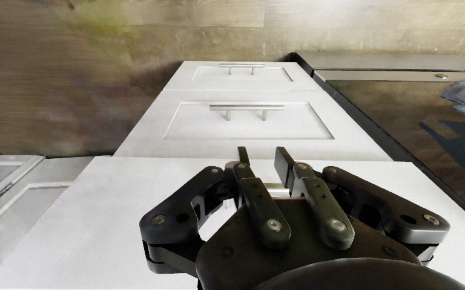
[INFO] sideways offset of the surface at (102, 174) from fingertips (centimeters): left by 19.0
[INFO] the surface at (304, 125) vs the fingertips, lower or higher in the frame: higher
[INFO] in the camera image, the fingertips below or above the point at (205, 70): below
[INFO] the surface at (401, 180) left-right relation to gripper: right
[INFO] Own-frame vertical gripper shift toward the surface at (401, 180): down
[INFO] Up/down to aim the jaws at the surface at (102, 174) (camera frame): down
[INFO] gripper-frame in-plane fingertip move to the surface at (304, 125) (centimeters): right by 12.6, down by 2.8
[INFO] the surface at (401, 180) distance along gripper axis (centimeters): 3.8
